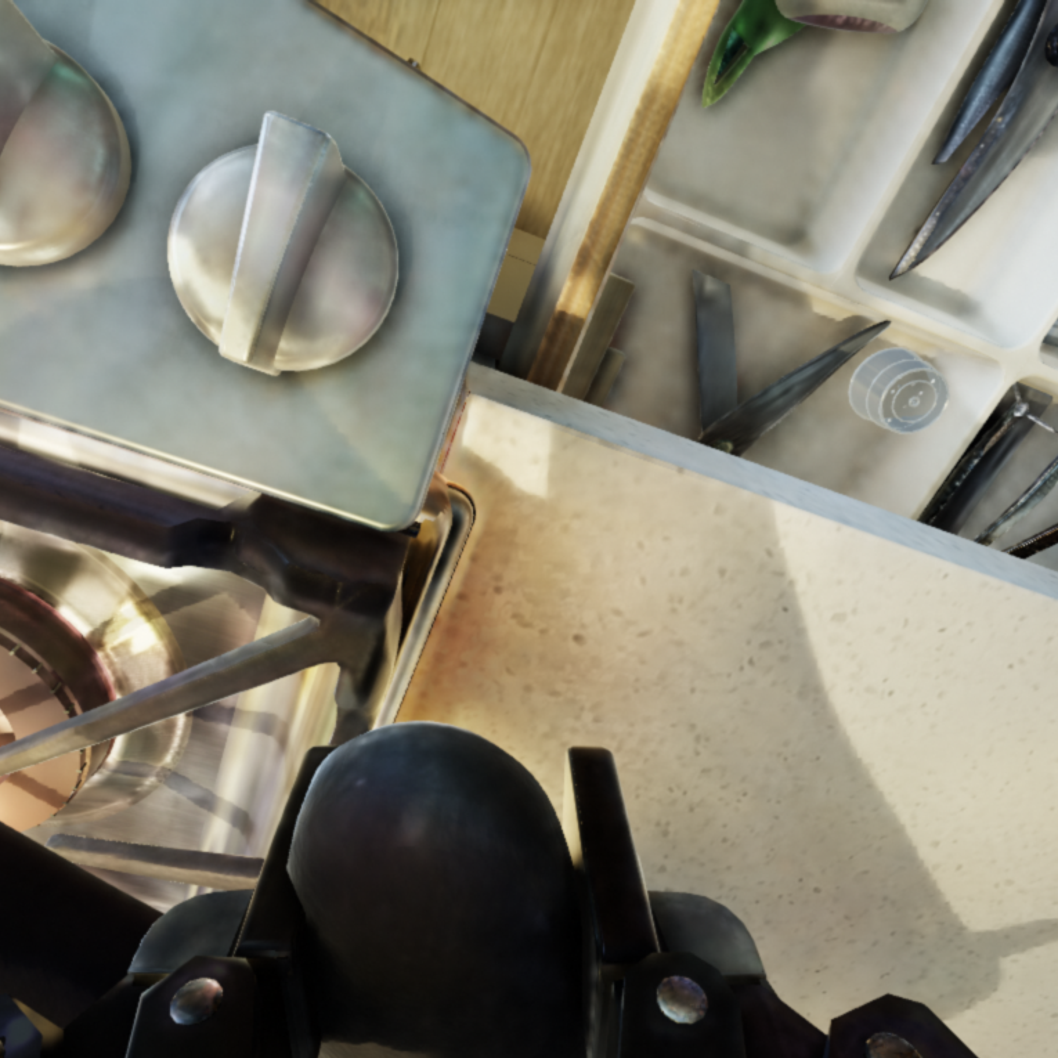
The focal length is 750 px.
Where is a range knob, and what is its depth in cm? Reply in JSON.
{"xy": [285, 256], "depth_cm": 16.1}
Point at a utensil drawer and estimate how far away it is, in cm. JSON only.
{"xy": [589, 201], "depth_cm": 27.6}
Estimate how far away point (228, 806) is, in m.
0.334
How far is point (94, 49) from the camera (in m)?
0.177
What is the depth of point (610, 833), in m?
0.098
